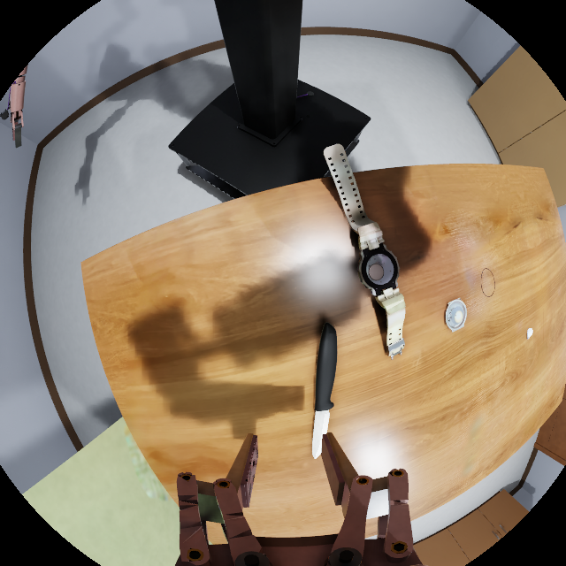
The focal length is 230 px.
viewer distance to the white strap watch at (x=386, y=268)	9.8 in
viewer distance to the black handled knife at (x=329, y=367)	9.9 in
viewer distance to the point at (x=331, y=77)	40.5 in
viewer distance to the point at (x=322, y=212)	10.5 in
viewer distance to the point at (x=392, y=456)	10.3 in
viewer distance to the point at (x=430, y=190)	10.6 in
